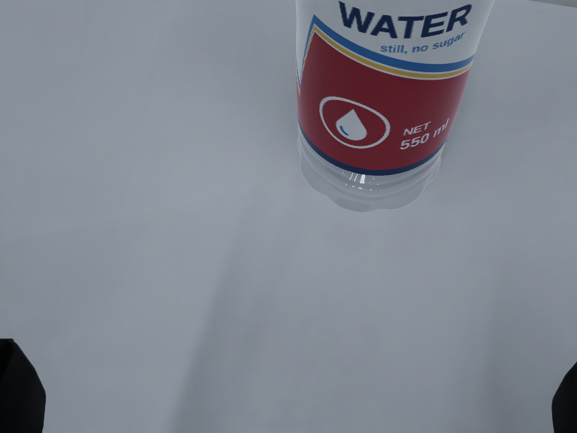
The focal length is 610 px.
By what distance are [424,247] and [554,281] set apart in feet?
0.17

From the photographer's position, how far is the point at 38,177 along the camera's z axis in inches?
11.07

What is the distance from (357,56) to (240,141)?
0.12 m

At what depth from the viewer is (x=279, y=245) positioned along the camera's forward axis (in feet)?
0.86

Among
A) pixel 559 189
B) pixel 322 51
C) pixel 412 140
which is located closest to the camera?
pixel 322 51

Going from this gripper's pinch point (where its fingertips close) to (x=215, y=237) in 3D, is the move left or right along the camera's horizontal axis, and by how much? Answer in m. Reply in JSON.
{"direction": "left", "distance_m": 0.033}

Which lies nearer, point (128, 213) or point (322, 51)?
point (322, 51)

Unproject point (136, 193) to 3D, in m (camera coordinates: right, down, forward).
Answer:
(-0.068, -0.010, 0.276)

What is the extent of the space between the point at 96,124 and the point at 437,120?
0.17m

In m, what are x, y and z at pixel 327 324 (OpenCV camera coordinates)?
(0.016, 0.043, 0.245)

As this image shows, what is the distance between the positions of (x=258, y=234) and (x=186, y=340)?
0.05m

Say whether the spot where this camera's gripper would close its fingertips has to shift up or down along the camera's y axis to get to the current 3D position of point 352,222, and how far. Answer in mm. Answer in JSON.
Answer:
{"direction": "up", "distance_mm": 27}

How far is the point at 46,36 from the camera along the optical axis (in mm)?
322

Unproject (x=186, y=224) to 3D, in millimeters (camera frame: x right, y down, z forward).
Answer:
(-44, 3, 268)

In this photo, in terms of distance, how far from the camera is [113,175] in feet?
0.92

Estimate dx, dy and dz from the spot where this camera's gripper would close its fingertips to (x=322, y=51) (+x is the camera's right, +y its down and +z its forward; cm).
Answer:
(0.9, -8.0, 7.4)

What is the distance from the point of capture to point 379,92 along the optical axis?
19.2 centimetres

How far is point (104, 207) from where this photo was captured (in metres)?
0.27

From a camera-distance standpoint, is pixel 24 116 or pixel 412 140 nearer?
pixel 412 140

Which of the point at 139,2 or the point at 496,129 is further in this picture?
the point at 139,2

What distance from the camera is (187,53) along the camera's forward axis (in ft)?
1.03

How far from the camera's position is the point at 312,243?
10.31 inches

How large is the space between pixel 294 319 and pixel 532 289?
0.319ft

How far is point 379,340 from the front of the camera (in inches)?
9.51

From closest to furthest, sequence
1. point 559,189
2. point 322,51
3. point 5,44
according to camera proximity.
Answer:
point 322,51 → point 559,189 → point 5,44

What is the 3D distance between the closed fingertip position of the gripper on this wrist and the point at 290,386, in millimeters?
123

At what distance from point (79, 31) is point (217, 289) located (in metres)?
0.17
